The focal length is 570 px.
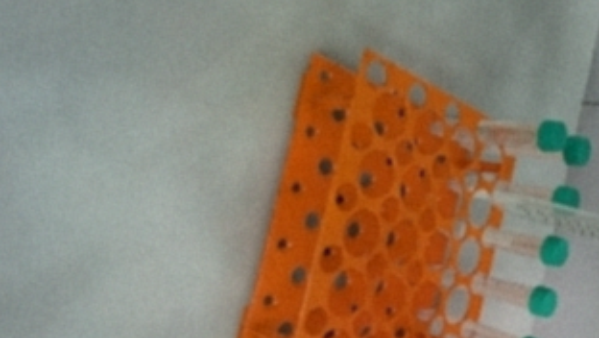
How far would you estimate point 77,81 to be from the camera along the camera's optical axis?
0.31m

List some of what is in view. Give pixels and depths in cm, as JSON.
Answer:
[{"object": "green capped test tube", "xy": [496, 235], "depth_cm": 40.0}]

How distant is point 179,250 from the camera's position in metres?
0.34

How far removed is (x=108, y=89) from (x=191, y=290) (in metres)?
0.12

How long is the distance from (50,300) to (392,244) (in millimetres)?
218

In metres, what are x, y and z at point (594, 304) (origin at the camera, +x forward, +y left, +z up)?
(0.532, -0.303, -0.139)

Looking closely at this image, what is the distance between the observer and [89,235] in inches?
12.39

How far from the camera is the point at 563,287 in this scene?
0.56 metres

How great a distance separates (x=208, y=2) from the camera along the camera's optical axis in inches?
13.37

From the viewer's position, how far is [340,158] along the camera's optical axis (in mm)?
326

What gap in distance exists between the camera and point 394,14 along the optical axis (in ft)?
1.36

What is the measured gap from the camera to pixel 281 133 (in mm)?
371

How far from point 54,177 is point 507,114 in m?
0.36

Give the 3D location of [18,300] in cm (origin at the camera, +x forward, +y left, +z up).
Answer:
(30.0, 12.3, -6.2)
